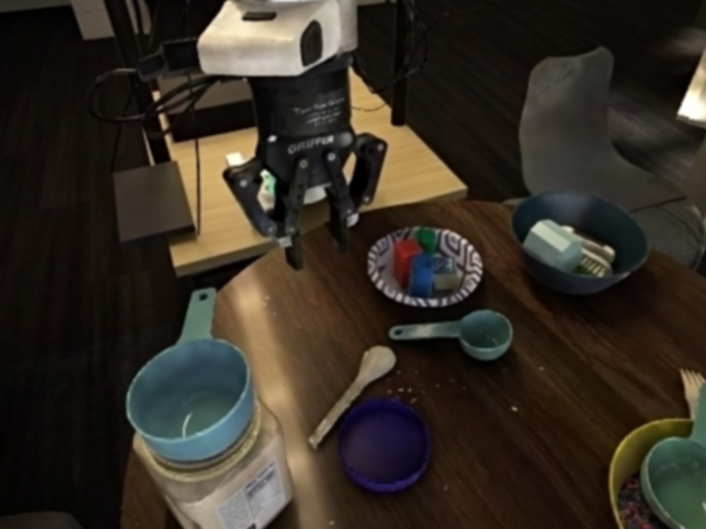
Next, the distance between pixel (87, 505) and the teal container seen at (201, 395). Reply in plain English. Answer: The distance is about 143.9 cm.
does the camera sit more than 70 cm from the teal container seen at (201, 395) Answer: No
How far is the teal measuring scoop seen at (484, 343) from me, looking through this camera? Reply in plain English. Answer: About 64.9 cm from the camera.
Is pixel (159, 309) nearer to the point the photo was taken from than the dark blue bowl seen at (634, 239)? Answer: No
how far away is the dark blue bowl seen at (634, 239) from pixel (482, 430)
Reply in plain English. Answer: 34.6 cm or so.
